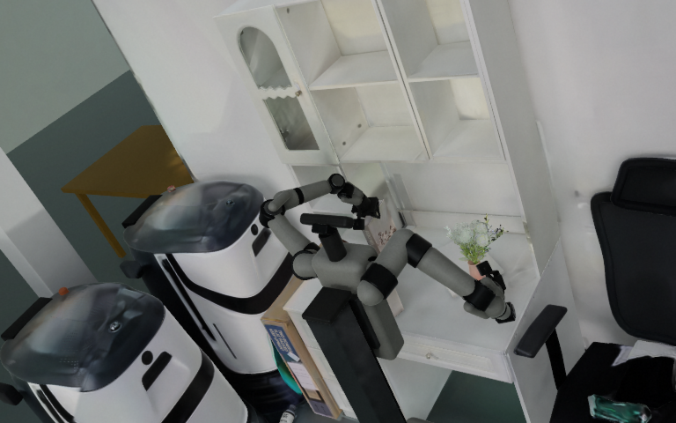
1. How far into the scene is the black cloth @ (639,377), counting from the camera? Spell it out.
Two hundred seventeen centimetres.
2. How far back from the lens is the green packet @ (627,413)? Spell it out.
Two hundred nine centimetres.
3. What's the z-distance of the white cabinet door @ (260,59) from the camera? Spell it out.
Two hundred thirty-nine centimetres.
